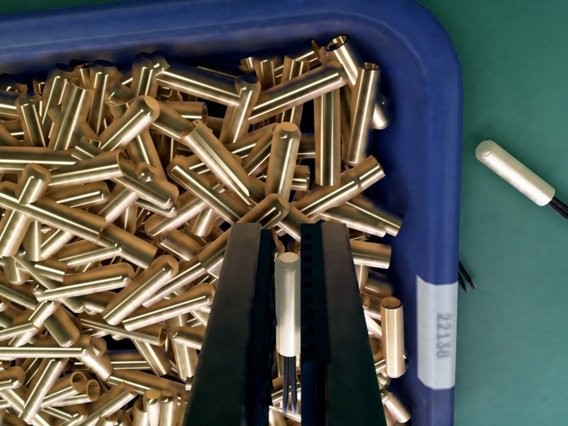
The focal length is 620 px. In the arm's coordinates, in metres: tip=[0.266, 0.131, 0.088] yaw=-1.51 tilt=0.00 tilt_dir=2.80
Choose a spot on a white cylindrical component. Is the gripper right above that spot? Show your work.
White cylindrical component: at (514, 166)
Going straight down, the gripper lands at: (290, 235)
Gap right in the image ≈ 0.056 m
Gap up in the image ≈ 0.010 m
Image right, in the arm's axes = (cos(yaw), sin(yaw)) = (cos(-1.51), sin(-1.51)) = (0.061, -0.998)
Image up, in the arm's axes = (-sin(yaw), cos(yaw)) = (0.998, 0.061)
Move = gap right × image right + gap up × image up = 0.056 × (0.061, -0.998) + 0.010 × (0.998, 0.061) = (0.013, -0.055) m
New position = tip + move = (0.266, 0.131) + (0.013, -0.055) = (0.279, 0.076) m
Distance to move = √(0.013² + (-0.055)²) = 0.057 m
Lined up (within 0.02 m)? 0.057 ≥ 0.02, so no
